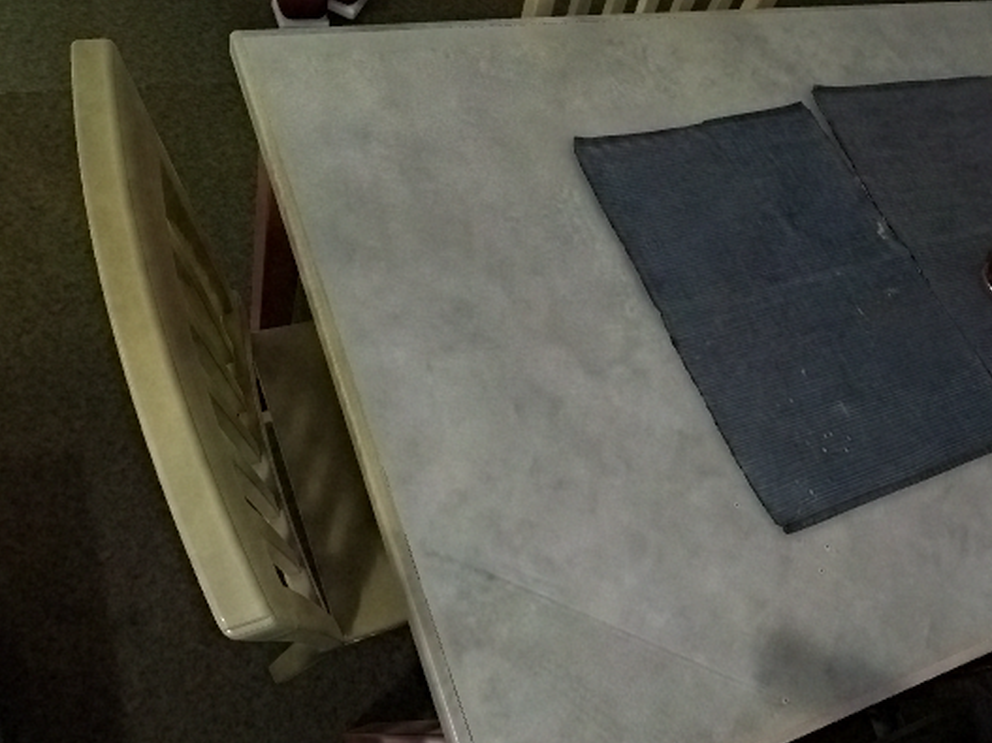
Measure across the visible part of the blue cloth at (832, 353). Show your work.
Physical span ~ 43.2 cm
Opposite edges: (706, 120), (905, 487)
Span in pixels = sqrt((905 - 706)**2 + (487 - 120)**2) = 417 px
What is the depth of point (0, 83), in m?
1.528
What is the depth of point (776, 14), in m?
0.908
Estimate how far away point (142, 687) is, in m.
1.135
